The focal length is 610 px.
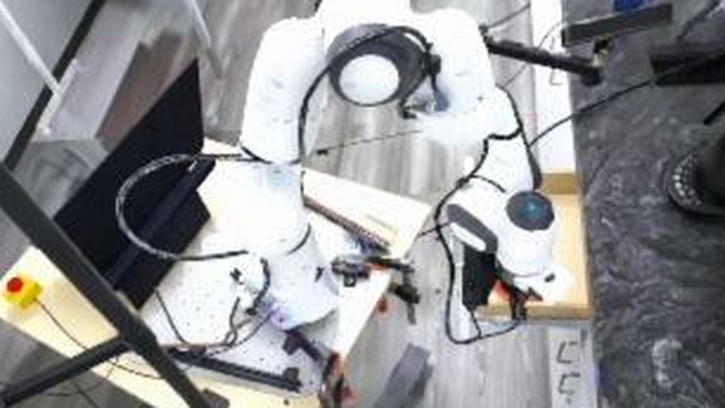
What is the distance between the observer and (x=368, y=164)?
2.739 meters

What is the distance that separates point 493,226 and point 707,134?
2.412 feet

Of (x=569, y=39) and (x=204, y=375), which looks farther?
(x=204, y=375)

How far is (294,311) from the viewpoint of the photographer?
118.9cm

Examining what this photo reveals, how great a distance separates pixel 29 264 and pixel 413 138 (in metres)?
1.764

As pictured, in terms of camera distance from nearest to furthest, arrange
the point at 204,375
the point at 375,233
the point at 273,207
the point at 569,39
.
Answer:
the point at 273,207, the point at 569,39, the point at 204,375, the point at 375,233

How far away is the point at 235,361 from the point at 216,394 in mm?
78

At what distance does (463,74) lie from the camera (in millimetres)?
802

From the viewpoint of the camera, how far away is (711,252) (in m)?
1.270

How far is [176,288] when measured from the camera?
1343mm

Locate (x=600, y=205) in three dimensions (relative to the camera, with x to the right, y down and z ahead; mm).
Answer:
(494, 10, 1377)

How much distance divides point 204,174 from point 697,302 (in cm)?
102.1

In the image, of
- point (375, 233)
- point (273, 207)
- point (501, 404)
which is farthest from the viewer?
point (501, 404)

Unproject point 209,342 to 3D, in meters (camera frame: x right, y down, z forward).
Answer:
(-0.329, 0.296, 1.242)

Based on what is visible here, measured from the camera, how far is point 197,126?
1359mm

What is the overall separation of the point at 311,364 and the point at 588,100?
3.048 feet

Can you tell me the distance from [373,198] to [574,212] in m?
0.498

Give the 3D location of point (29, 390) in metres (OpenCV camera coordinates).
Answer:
(-0.510, 0.283, 0.849)

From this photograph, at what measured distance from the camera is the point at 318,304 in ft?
3.947

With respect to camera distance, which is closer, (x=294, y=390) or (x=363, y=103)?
(x=363, y=103)

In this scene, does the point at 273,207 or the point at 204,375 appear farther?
the point at 204,375

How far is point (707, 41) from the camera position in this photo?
1641 mm

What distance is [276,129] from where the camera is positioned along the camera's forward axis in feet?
2.779
